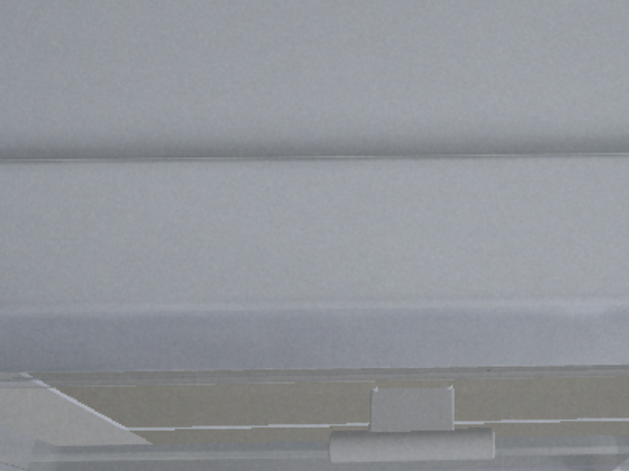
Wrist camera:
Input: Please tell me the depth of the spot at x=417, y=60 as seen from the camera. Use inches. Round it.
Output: About 3 in
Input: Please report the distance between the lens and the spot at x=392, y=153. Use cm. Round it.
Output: About 7 cm
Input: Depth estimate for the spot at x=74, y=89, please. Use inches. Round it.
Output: About 3 in
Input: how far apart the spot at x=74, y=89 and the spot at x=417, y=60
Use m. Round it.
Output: About 0.04 m
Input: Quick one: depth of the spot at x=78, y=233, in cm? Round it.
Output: About 7 cm
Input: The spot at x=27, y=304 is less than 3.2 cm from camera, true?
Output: No
